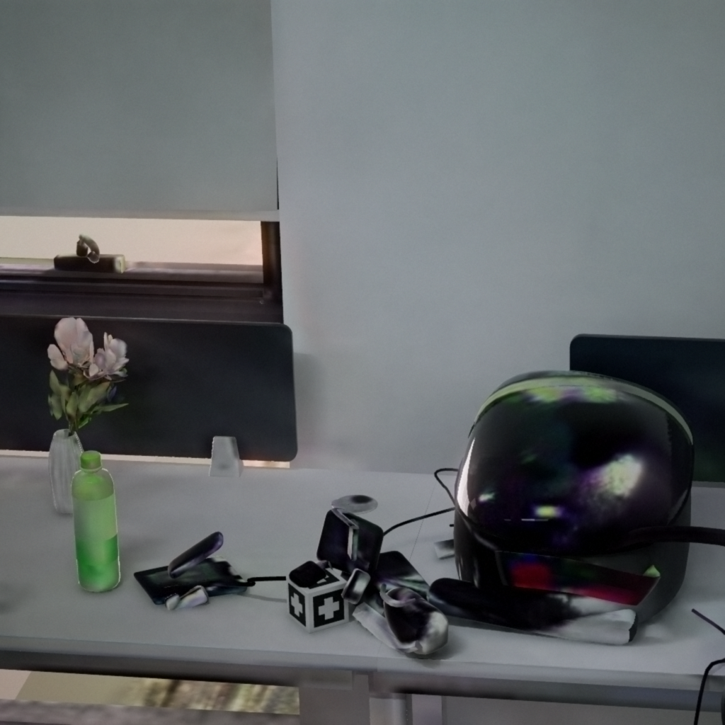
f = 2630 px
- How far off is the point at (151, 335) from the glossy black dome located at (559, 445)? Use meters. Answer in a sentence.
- It comes to 0.78 meters.
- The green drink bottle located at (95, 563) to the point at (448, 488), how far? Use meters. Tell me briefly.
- Looks like 0.63 meters.
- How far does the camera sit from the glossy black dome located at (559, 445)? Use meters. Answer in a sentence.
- I'd estimate 3.71 meters.
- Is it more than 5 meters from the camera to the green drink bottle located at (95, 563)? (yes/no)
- No.
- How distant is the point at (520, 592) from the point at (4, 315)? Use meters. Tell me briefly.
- Close to 1.03 meters.
